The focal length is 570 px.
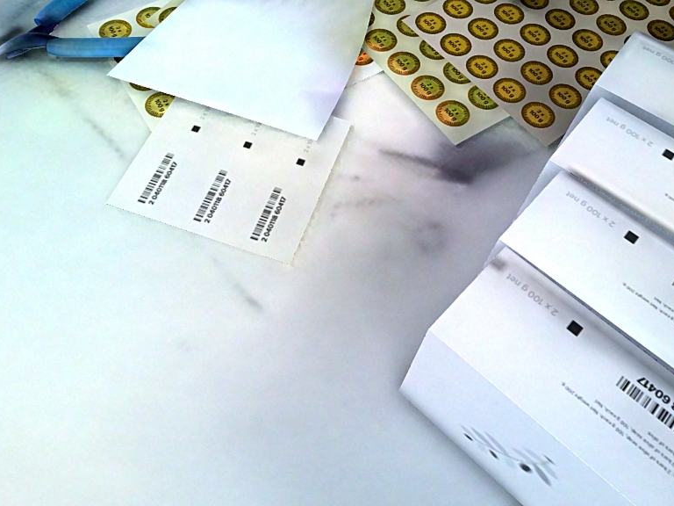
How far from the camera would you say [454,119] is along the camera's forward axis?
1.156ft

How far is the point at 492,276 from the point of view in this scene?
8.21 inches

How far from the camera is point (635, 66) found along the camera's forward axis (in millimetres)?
261

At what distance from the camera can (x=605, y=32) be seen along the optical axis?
392 millimetres

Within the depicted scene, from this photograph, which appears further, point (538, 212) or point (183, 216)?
point (183, 216)

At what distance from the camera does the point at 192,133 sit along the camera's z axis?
0.341 metres

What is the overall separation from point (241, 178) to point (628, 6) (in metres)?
0.309

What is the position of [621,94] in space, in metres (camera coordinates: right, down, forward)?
(0.129, -0.072, 0.253)

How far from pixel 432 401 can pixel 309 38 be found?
0.253m

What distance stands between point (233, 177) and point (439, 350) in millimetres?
175

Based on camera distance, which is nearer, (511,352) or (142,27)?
(511,352)

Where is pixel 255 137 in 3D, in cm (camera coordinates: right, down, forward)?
(-4.9, -6.9, 34.0)

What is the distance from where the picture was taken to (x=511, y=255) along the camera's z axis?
0.213m

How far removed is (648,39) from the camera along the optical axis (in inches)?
10.63

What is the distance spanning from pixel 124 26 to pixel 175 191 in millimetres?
143

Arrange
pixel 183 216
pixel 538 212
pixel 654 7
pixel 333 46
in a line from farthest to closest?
pixel 654 7, pixel 333 46, pixel 183 216, pixel 538 212

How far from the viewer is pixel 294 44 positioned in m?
0.375
